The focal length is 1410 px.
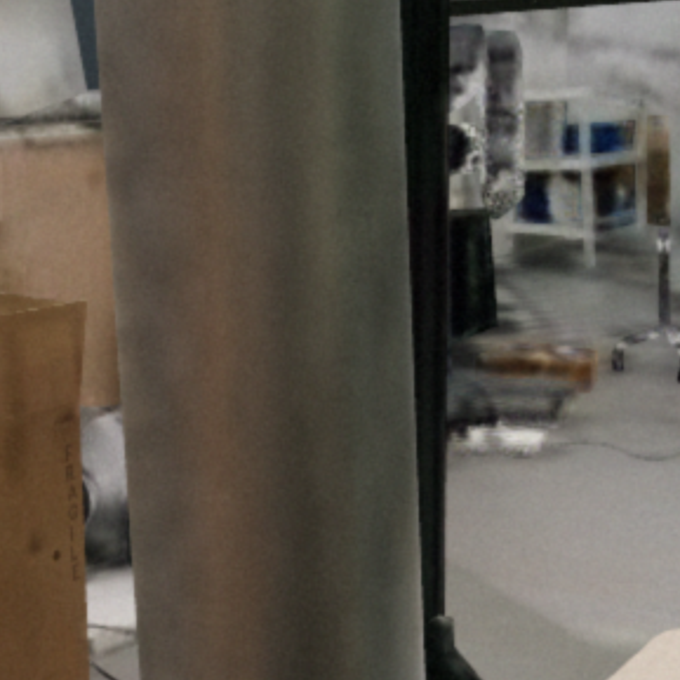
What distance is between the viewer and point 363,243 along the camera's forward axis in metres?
0.08

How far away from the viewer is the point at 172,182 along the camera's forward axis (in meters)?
0.08

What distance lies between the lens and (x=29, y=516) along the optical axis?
1.92 meters

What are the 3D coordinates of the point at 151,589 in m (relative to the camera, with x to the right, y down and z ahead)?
(-0.011, 0.015, 0.083)

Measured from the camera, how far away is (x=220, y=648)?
0.08m

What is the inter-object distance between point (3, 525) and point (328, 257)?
1875 mm

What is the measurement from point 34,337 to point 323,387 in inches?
74.46

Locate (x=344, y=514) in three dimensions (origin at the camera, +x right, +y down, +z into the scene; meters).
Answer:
(0.000, 0.010, 0.080)

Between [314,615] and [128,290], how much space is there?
0.070ft

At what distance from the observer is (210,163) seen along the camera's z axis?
7.6 cm

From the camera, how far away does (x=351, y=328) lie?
0.259 ft

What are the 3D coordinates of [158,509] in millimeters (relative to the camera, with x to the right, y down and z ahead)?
(-11, 10, 82)

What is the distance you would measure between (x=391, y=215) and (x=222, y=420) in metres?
0.01

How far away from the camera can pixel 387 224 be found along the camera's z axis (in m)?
0.08

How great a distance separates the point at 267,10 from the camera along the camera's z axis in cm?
7.4

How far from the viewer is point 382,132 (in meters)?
0.08
